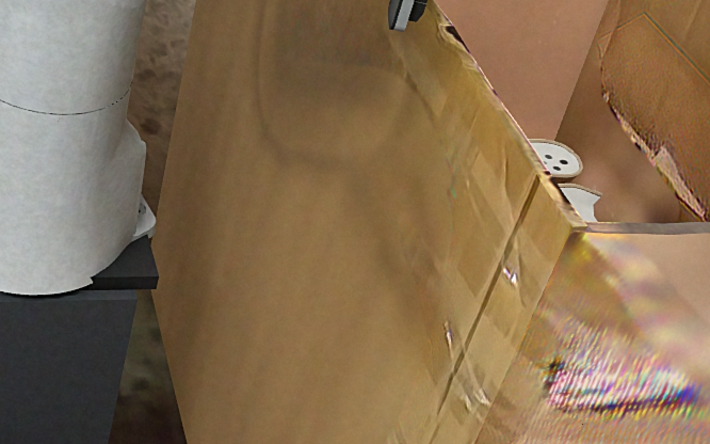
The spot at pixel <75, 272> is at a depth of 38.6 in.
The camera is separated from the spot at pixel <398, 348> by 31.4 in.
From the viewpoint of this photo, the spot at pixel <553, 346> is 27.1 in away.
From the viewpoint of this photo, the spot at pixel <349, 415> is 33.8 in away.
